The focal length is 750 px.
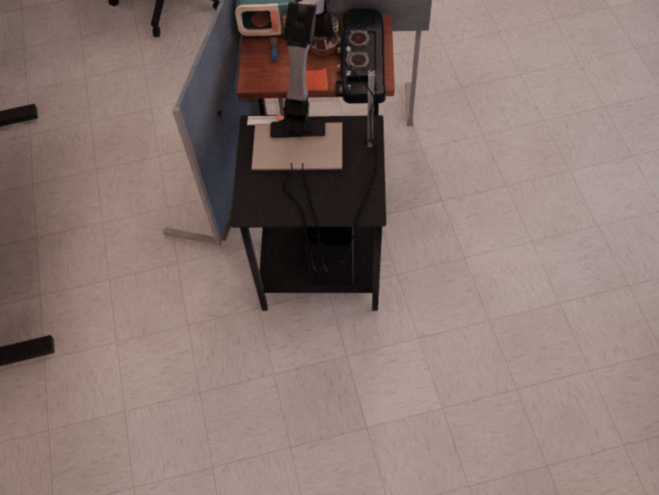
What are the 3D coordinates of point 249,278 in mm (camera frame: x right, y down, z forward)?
(-349, 136, 3240)

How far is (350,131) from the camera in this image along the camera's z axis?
2721mm

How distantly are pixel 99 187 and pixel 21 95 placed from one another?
766mm

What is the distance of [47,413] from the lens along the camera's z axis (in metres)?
2.969

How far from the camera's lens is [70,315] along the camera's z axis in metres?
3.181

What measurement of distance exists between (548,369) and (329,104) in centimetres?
163.9

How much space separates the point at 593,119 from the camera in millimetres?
3602

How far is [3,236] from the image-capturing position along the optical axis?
3.391 meters

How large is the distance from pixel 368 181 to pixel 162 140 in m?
1.427

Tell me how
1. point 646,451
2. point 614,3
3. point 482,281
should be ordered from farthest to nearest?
point 614,3, point 482,281, point 646,451

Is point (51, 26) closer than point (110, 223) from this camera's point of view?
No

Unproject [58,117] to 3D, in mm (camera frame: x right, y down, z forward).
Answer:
(-1361, -654, 3730)

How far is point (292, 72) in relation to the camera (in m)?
2.534

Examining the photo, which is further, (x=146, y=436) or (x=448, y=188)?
(x=448, y=188)

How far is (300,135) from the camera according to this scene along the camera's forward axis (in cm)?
269.9

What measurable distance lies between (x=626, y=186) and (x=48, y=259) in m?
2.622

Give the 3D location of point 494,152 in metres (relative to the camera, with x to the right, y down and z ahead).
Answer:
(0.774, -0.445, 3.526)

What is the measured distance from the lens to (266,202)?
2581 millimetres

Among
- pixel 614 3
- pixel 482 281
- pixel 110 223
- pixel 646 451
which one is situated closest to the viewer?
pixel 646 451

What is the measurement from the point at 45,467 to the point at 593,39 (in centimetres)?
325.5

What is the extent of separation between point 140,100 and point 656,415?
9.024 ft

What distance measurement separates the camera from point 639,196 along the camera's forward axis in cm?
337.8

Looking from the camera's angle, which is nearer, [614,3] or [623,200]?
[623,200]
